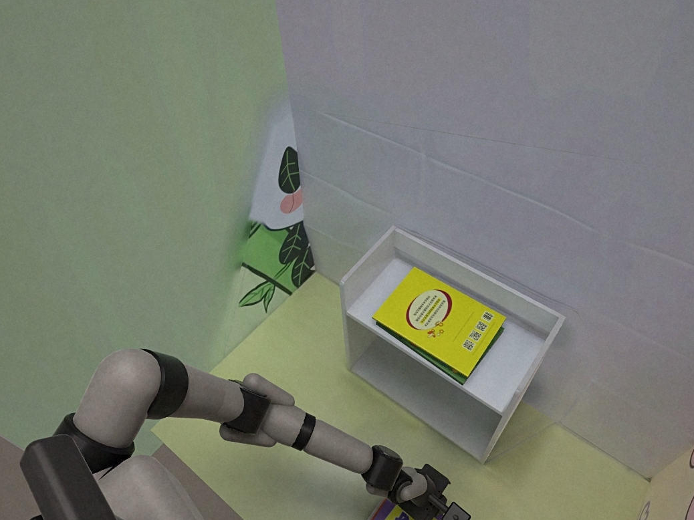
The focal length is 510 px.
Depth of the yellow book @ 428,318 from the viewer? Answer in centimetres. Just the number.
104.6
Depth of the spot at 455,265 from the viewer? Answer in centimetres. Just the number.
104.6
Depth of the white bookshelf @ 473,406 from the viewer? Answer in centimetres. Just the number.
123.6
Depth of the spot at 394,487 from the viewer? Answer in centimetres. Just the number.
93.9
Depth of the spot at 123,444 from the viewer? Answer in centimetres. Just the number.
64.1
